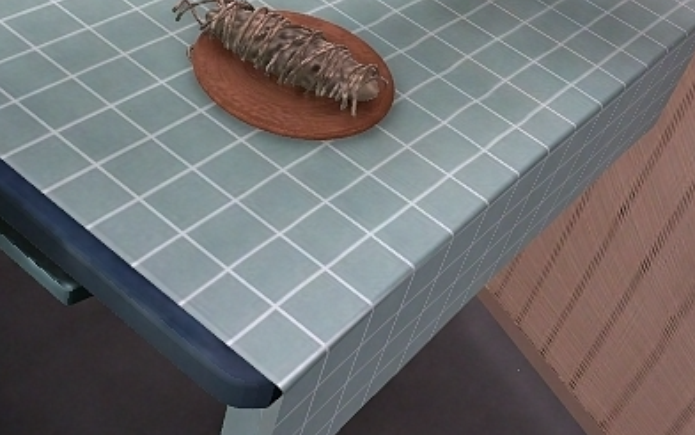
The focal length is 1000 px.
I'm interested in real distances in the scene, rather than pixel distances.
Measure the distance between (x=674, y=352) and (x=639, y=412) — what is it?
0.125 m

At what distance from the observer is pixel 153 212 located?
62.2 cm

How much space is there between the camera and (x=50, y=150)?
64.1 cm

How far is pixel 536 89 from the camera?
0.820 meters

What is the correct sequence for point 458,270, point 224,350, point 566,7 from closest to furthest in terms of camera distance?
point 224,350 → point 458,270 → point 566,7

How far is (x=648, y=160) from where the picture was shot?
4.177ft

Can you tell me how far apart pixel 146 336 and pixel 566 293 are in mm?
981

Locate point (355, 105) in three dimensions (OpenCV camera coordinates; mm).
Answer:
(6, -79, 705)

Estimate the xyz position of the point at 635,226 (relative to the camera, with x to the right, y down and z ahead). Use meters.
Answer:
(0.383, 0.012, 1.315)

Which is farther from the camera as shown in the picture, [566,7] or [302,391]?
[566,7]

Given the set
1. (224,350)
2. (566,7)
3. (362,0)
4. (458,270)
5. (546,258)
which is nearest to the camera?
(224,350)

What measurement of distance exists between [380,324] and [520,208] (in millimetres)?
210

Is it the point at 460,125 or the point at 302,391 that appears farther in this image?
the point at 460,125

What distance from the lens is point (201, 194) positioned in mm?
642

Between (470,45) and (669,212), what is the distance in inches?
21.07

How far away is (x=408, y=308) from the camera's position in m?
0.683

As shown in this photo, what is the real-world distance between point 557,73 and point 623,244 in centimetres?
55.5

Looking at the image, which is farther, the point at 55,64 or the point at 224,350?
the point at 55,64

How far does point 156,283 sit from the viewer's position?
581mm

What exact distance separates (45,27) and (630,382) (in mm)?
970

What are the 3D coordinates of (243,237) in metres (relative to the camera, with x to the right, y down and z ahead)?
(-0.065, 0.012, 0.624)

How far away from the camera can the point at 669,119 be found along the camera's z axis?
123.1cm

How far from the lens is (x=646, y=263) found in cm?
131.3
